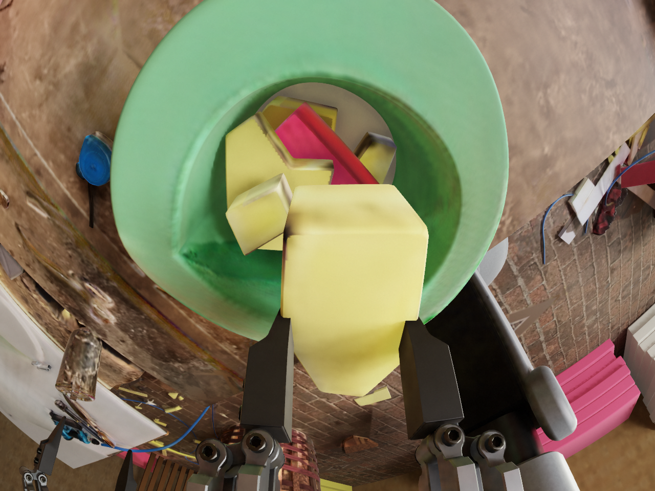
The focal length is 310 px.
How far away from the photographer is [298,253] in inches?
3.58

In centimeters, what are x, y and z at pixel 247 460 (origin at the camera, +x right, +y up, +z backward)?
(-2.1, -5.6, -6.5)

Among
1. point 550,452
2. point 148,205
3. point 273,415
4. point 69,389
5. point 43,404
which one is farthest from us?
point 43,404

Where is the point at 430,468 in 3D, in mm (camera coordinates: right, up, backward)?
(32, -69, -75)

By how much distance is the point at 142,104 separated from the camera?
114 millimetres

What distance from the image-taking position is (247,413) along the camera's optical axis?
3.01 inches

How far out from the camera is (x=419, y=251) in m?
0.089

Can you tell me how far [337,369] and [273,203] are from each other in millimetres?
88

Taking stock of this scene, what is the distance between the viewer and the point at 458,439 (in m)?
0.066

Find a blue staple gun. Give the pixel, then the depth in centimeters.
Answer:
[68, 425], 64.5 centimeters

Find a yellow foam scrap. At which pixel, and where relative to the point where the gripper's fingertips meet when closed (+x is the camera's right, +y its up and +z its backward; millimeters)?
[359, 250], offset (2, 17, 37)

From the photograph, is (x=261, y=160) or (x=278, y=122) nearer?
(x=261, y=160)

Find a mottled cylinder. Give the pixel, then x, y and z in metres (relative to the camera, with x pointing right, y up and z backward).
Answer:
[86,363], at (-0.430, -0.212, -0.407)

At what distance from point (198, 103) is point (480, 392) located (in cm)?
57.6

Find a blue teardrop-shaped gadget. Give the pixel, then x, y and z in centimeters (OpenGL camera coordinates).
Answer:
(91, 147), at (-26.2, 10.9, -26.2)

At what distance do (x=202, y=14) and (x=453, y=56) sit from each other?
10.8 cm

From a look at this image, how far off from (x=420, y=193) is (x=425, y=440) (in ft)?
0.571

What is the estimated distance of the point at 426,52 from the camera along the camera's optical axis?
11.0 cm

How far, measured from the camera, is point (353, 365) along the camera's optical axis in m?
0.119

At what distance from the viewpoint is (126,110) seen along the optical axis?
11.4 centimetres

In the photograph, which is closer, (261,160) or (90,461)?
(261,160)
